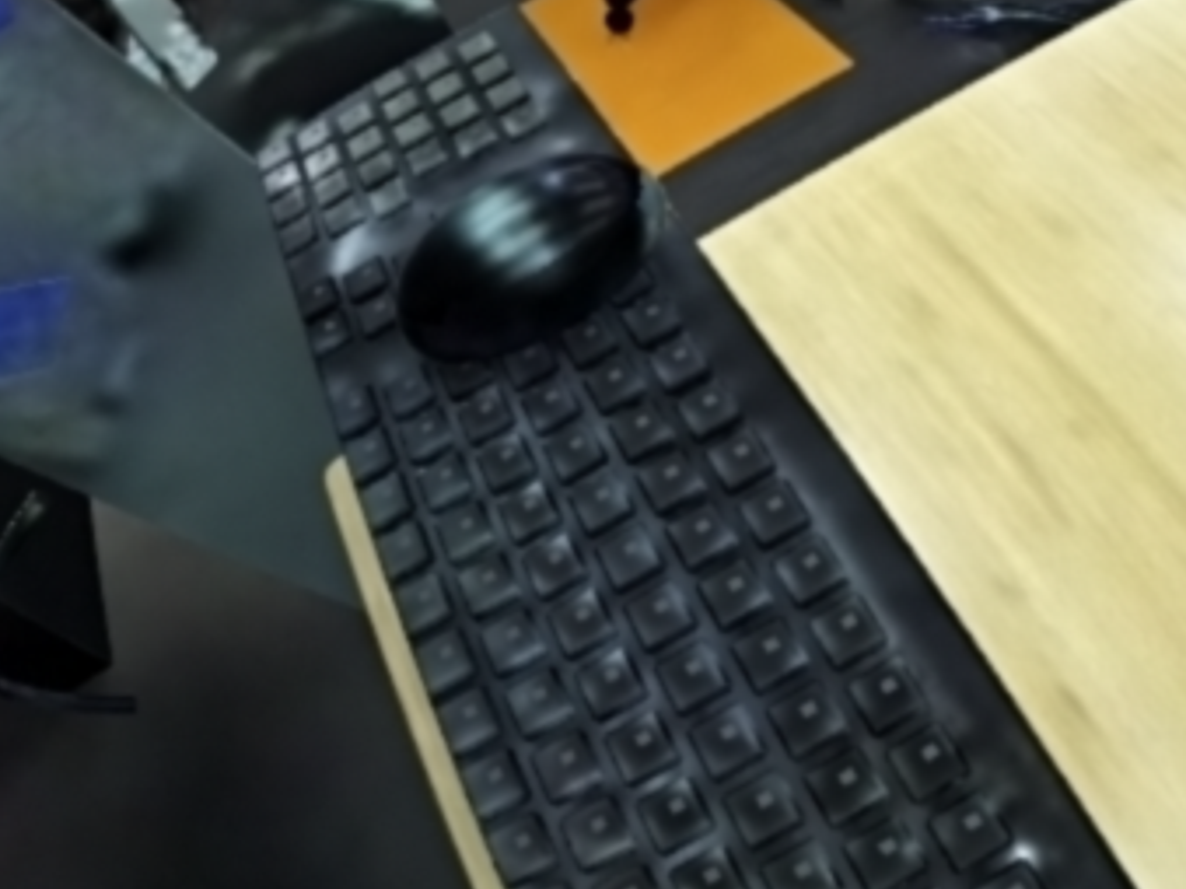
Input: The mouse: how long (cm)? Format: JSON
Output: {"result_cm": 9.1}
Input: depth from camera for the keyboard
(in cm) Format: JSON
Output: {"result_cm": 28.0}
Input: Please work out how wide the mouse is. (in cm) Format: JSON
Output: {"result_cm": 5.3}
